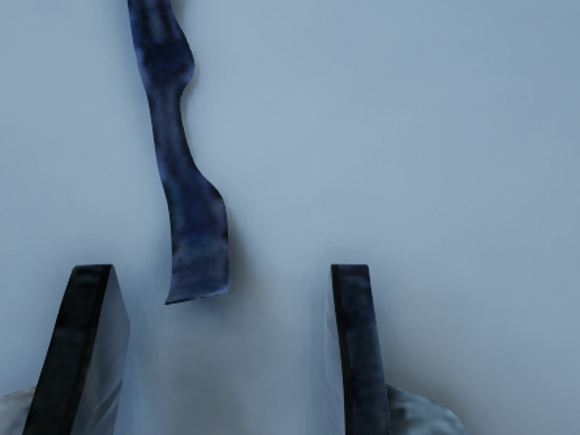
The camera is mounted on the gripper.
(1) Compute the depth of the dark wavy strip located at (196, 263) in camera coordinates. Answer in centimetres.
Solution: 12.8 cm.
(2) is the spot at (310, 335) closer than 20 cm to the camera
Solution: Yes.
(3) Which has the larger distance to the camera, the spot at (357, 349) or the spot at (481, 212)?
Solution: The spot at (481, 212).
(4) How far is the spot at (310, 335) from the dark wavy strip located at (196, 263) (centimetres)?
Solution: 2.9 cm.
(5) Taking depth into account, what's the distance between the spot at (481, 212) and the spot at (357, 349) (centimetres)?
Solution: 5.8 cm.
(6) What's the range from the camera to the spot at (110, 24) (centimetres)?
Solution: 15.4 cm.
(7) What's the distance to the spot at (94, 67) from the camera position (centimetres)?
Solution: 15.1 cm.
